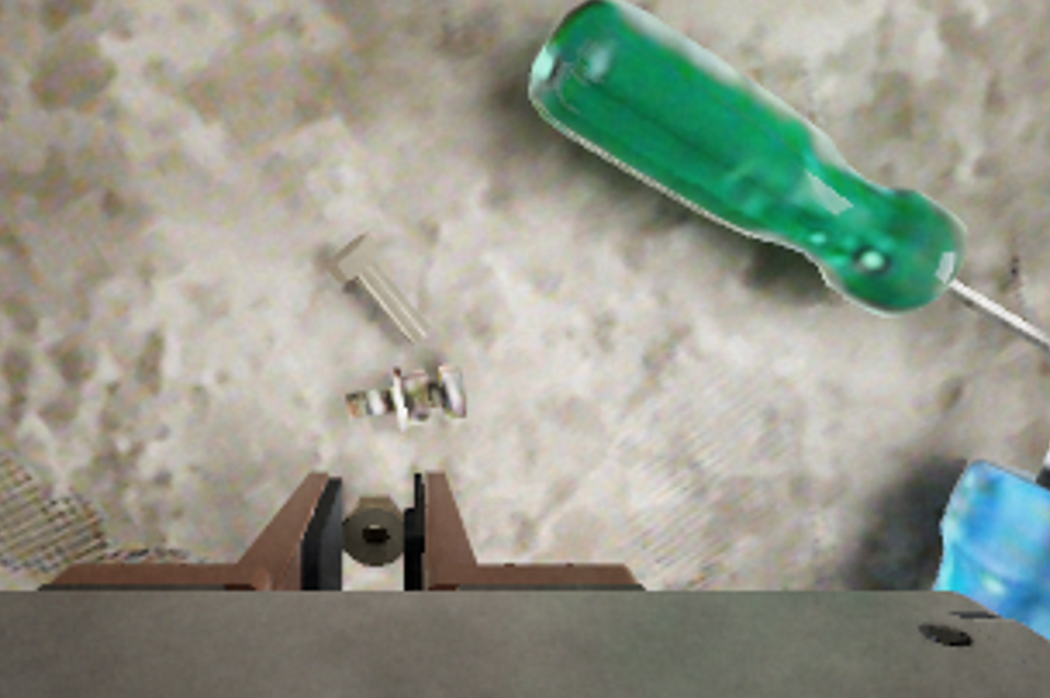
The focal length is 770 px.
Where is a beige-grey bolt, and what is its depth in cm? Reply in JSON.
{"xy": [364, 257], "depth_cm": 16.5}
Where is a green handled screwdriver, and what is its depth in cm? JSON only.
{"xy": [758, 143], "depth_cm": 14.9}
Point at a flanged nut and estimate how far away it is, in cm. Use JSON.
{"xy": [364, 513], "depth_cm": 15.9}
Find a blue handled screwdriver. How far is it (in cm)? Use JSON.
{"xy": [1013, 558], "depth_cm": 16.3}
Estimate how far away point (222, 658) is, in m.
0.072
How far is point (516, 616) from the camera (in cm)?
8.1
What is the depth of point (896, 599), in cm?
8.4
